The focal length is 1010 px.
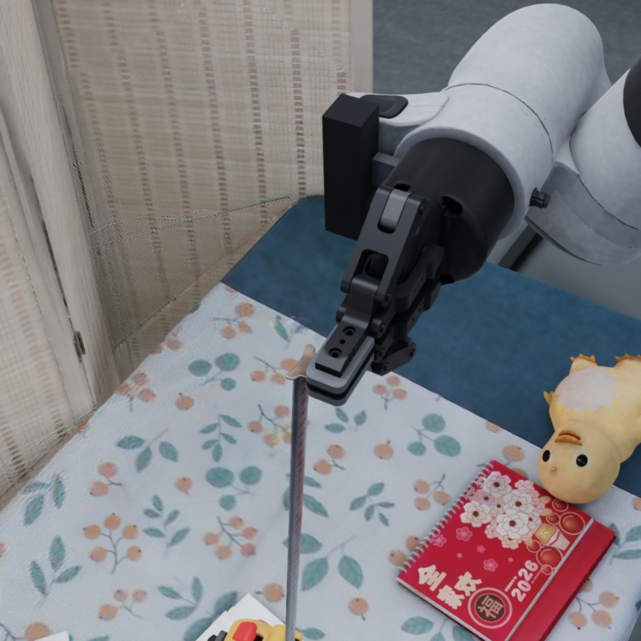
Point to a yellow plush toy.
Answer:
[608,426]

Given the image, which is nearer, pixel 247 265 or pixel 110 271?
pixel 247 265

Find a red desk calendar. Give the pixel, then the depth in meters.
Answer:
(538, 548), 1.185 meters

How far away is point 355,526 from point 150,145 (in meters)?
0.734

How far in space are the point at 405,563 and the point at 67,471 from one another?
1.448 feet

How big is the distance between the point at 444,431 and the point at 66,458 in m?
0.490

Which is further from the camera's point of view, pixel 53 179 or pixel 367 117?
pixel 53 179

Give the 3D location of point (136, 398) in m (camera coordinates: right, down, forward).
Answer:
(-0.248, 0.106, 1.362)

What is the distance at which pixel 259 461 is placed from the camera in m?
1.294

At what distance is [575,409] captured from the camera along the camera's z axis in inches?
48.69

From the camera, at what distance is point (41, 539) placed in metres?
1.216

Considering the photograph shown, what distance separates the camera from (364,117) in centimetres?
58.7

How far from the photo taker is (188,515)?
48.84 inches

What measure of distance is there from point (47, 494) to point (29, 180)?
415 mm

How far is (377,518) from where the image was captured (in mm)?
1236

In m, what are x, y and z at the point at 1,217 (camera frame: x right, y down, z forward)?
(-0.341, -0.110, 1.080)

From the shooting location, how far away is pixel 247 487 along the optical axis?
126.8 centimetres

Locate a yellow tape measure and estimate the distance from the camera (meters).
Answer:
(256, 632), 0.818 meters

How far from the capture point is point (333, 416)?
1342mm

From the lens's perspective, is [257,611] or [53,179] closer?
[257,611]
